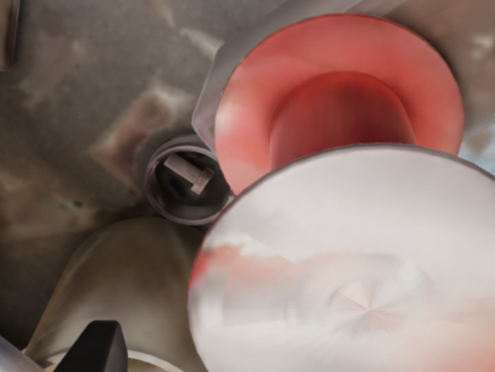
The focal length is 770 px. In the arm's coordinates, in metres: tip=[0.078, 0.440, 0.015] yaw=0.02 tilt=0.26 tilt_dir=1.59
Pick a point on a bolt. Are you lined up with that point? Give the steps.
Bolt: pixel (200, 180)
Going straight down, the gripper lands at: (362, 323)
Error right in the image ~ -0.047 m
Error up in the image ~ -0.064 m (measured parallel to the ground, though from here the point appears above the landing spot)
Image right, in the arm's axes = (cos(yaw), sin(yaw)) = (cos(0.02), sin(0.02)) = (1.000, 0.020)
Image up, in the arm's axes = (-sin(yaw), cos(yaw)) = (-0.020, 1.000)
Move = error right * image right + error up * image up = -0.047 * (1.000, 0.020) + (-0.064) * (-0.020, 1.000) = (-0.046, -0.065) m
Goal = tip + move = (0.078, 0.440) + (-0.046, -0.065) = (0.032, 0.375) m
Distance to move = sqrt((-0.046)**2 + (-0.065)**2) = 0.080 m
Lined up (within 0.02 m)? 0.080 >= 0.02, so no
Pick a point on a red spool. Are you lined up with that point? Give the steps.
Red spool: pixel (369, 191)
Going straight down, the gripper lands at: (362, 323)
Error right in the image ~ -0.001 m
Error up in the image ~ 0.024 m
Image right, in the arm's axes = (cos(yaw), sin(yaw)) = (cos(0.02), sin(0.02)) = (1.000, 0.020)
Image up, in the arm's axes = (-sin(yaw), cos(yaw)) = (-0.020, 1.000)
Move = error right * image right + error up * image up = -0.001 * (1.000, 0.020) + 0.024 * (-0.020, 1.000) = (-0.001, 0.024) m
Goal = tip + move = (0.078, 0.440) + (-0.001, 0.024) = (0.077, 0.464) m
Distance to move = sqrt((-0.001)**2 + 0.024**2) = 0.024 m
Lined up (within 0.02 m)? 0.024 >= 0.02, so no
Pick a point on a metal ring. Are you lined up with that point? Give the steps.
Metal ring: pixel (151, 188)
Going straight down, the gripper lands at: (362, 323)
Error right in the image ~ -0.065 m
Error up in the image ~ -0.068 m (measured parallel to the ground, though from here the point appears above the landing spot)
Image right, in the arm's axes = (cos(yaw), sin(yaw)) = (cos(0.02), sin(0.02)) = (1.000, 0.020)
Image up, in the arm's axes = (-sin(yaw), cos(yaw)) = (-0.020, 1.000)
Move = error right * image right + error up * image up = -0.065 * (1.000, 0.020) + (-0.068) * (-0.020, 1.000) = (-0.064, -0.069) m
Goal = tip + move = (0.078, 0.440) + (-0.064, -0.069) = (0.014, 0.371) m
Distance to move = sqrt((-0.064)**2 + (-0.069)**2) = 0.094 m
Lined up (within 0.02 m)? 0.094 >= 0.02, so no
